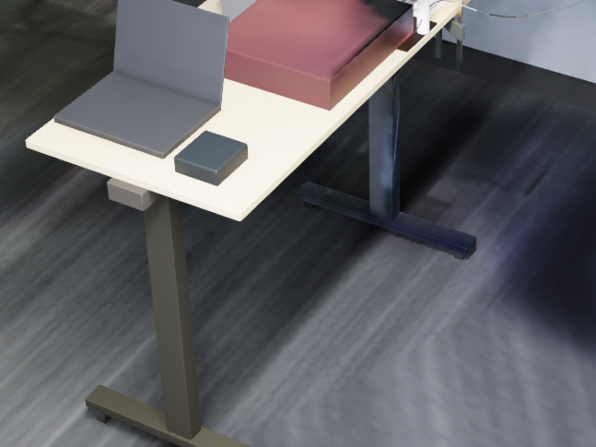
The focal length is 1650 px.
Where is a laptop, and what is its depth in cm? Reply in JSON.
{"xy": [147, 72], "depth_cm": 402.1}
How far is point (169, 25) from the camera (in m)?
3.950
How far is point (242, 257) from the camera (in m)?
5.011
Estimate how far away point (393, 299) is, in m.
4.842
